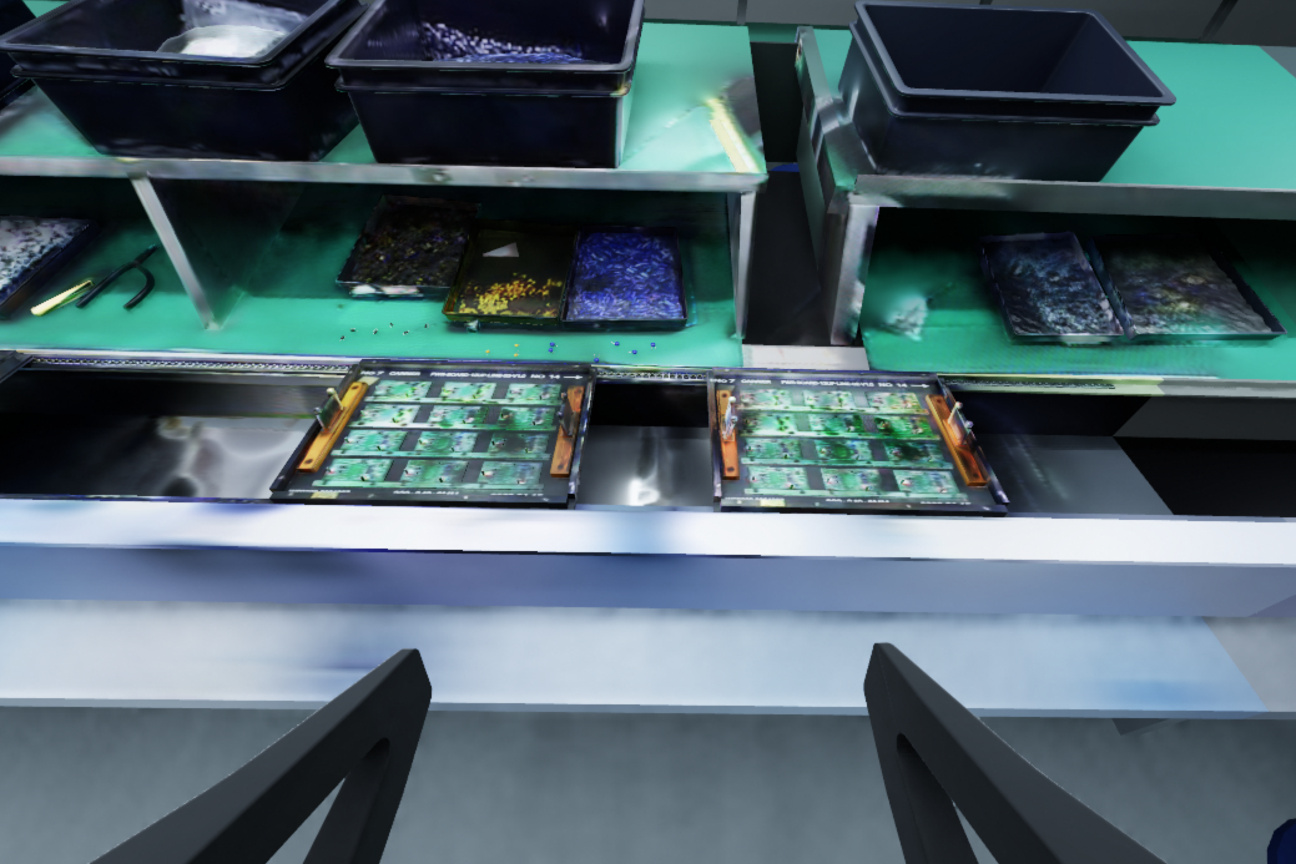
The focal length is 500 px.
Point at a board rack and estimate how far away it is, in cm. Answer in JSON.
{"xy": [803, 454], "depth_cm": 59.6}
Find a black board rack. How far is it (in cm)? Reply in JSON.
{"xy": [362, 383], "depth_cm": 64.6}
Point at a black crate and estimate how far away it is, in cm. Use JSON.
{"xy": [1067, 104], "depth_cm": 55.1}
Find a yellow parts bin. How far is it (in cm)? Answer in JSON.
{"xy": [527, 291], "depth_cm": 75.6}
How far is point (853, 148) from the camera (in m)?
0.651
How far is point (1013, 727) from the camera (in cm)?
110.8
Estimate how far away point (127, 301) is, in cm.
73.0
